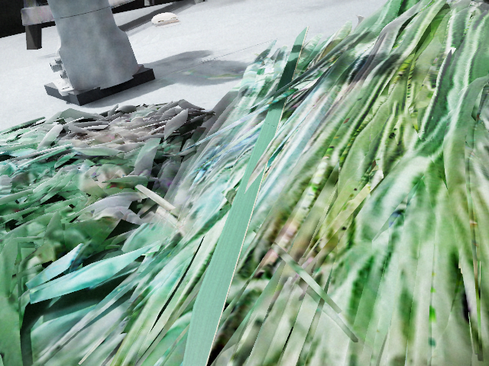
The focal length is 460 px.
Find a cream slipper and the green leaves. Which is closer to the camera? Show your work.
Cream slipper: at (170, 20), depth ≈ 175.1 cm
Green leaves: at (288, 230), depth ≈ 33.2 cm
Compare the depths: 33.2 < 175.1
Closer to the camera: green leaves
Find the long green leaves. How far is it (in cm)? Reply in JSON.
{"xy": [289, 70], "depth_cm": 72.6}
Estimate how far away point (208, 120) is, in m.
0.654
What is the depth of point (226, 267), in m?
0.307
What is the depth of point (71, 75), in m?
0.903
